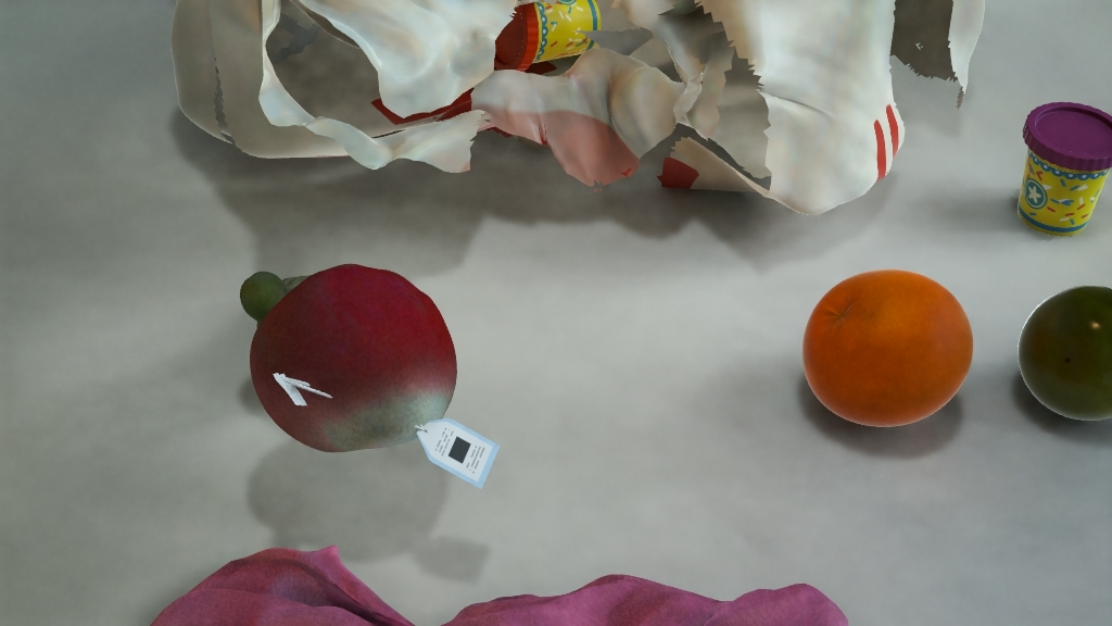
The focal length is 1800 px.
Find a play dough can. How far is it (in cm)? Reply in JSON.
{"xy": [1069, 208], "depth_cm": 94.7}
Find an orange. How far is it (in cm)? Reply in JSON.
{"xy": [871, 320], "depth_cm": 79.9}
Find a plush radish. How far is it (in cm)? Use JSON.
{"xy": [339, 332], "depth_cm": 70.9}
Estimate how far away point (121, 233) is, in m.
0.920
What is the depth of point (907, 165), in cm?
100.5
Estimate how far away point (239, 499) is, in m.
0.782
